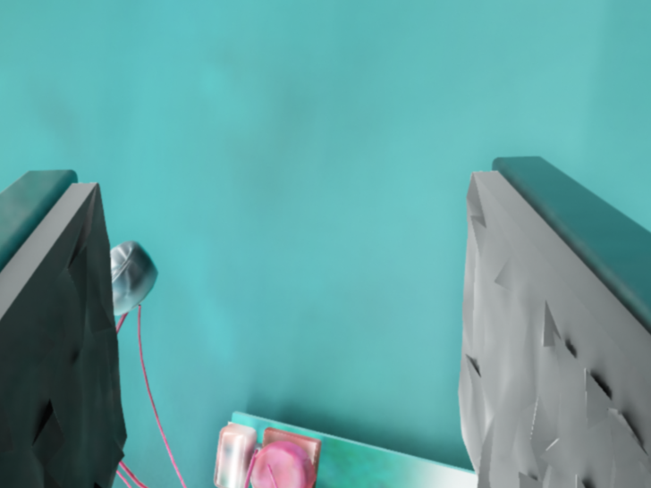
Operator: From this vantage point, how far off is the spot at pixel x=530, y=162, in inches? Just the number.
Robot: 2.9
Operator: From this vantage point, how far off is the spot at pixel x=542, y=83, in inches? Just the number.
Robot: 4.4
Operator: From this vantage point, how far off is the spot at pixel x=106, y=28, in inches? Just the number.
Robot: 5.2
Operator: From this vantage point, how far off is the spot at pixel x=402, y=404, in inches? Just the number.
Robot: 4.7
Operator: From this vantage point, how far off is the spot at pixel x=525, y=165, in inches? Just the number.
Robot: 2.8
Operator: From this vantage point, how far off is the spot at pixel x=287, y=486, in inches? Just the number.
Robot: 4.6
